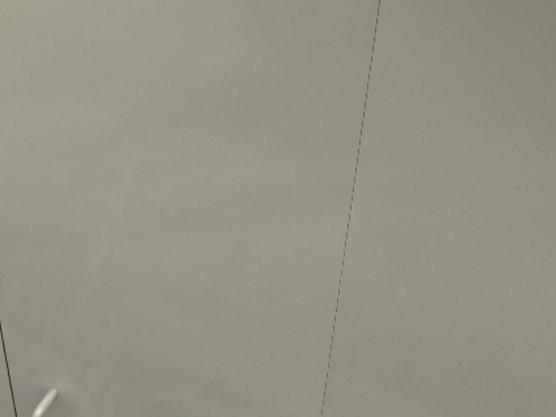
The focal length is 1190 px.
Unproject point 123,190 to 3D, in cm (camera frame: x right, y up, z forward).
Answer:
(-9.6, 1.1, 73.5)

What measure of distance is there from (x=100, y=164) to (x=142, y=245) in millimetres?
65

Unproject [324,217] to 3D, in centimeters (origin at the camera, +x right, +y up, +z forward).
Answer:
(2.6, -0.5, 67.2)

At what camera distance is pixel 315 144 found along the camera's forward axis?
640 millimetres

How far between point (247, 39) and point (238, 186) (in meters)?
0.104

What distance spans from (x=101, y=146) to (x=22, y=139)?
62mm

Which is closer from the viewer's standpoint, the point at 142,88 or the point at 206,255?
the point at 142,88

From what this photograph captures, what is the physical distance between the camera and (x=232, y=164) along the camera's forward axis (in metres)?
0.678

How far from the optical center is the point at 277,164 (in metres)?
0.662

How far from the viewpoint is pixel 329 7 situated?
0.580m

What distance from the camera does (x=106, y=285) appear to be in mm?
807

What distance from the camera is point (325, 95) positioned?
2.019 feet

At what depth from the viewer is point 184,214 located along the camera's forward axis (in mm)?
724

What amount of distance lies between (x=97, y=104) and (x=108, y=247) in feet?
0.395

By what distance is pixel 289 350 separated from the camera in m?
0.764

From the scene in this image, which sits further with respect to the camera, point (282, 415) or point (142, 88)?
point (282, 415)

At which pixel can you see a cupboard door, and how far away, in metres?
(133,46), 0.654 metres
